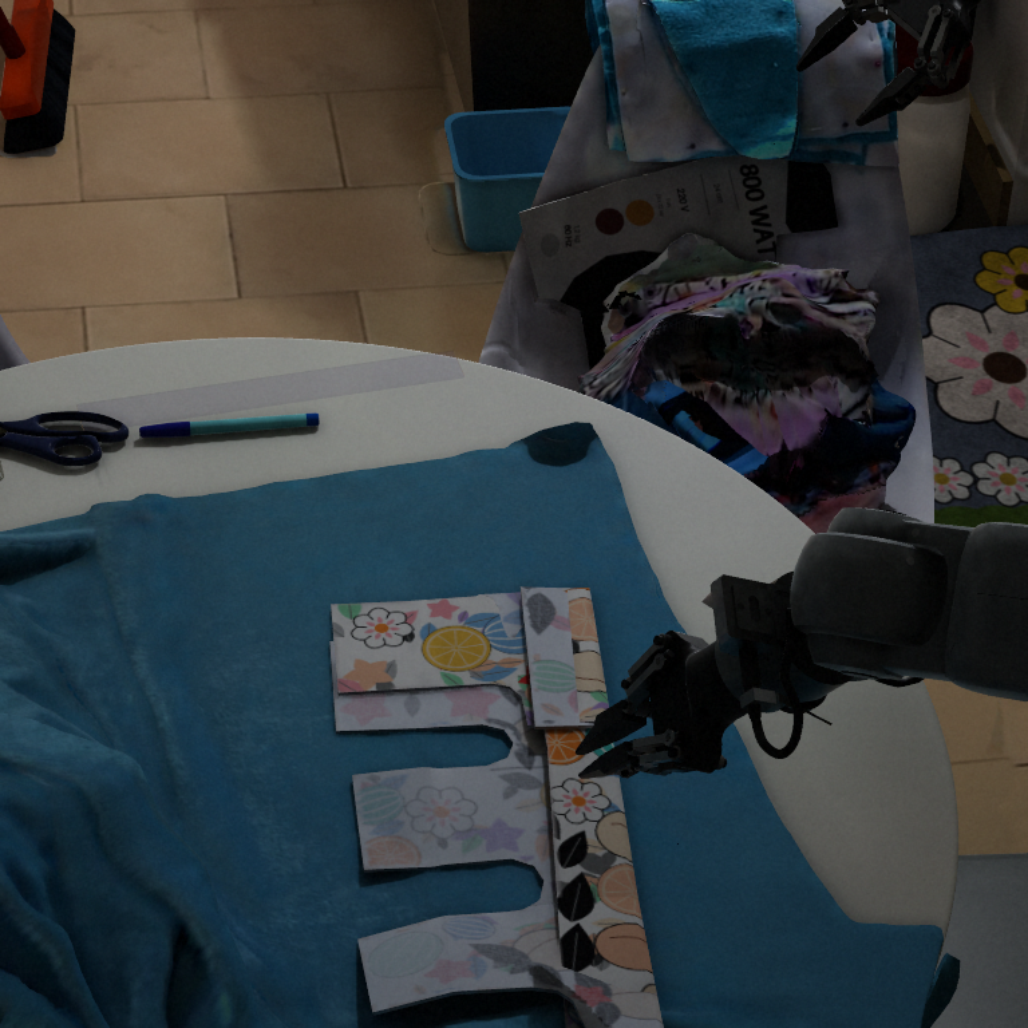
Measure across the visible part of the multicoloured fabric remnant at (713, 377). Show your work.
True size ~ 24.3 cm
Edges: (615, 397), (867, 346)
Apparent size = sqrt((867 - 615)**2 + (397 - 346)**2) = 257 px
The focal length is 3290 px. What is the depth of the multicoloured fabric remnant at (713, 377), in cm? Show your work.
Distance = focal length * true size / apparent size = 3290 * 24.3 / 257 = 311.1 cm
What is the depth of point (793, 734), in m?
1.931
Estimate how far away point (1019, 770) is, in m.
3.430
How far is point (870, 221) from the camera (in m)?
3.107
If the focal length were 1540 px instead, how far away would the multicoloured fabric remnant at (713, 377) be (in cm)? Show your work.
Distance = focal length * true size / apparent size = 1540 * 24.3 / 257 = 145.6 cm
